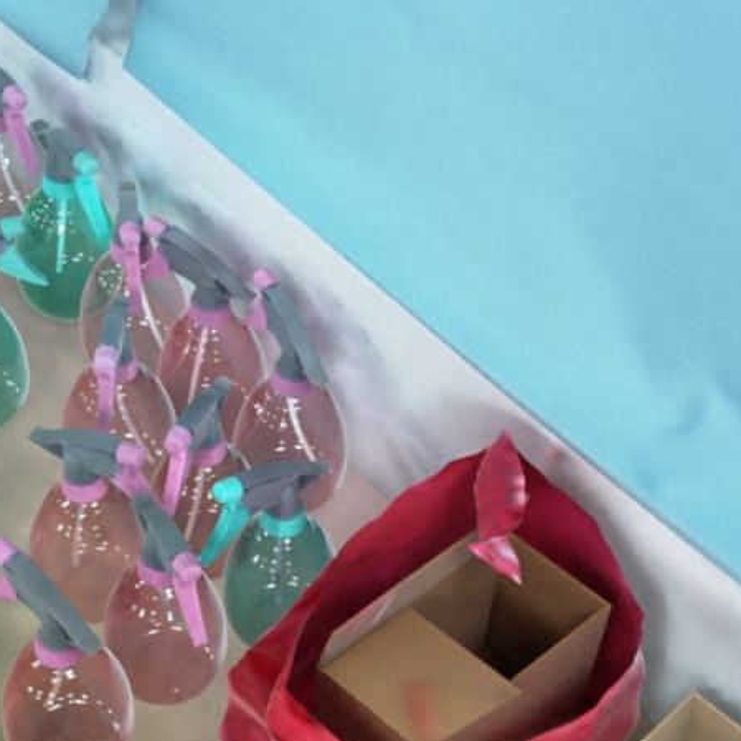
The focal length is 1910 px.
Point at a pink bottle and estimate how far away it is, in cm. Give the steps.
Pixel: (91, 693)
Opposite edges: (1, 706), (135, 722)
Apparent span = sqrt((135 - 1)**2 + (722 - 706)**2) = 135 px
Real span ~ 8.9 cm
Depth = focal length * real span / apparent span = 1910 * 8.9 / 135 = 125.9 cm
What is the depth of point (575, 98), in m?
1.142
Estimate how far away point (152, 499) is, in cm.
127.4
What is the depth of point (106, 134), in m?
1.474
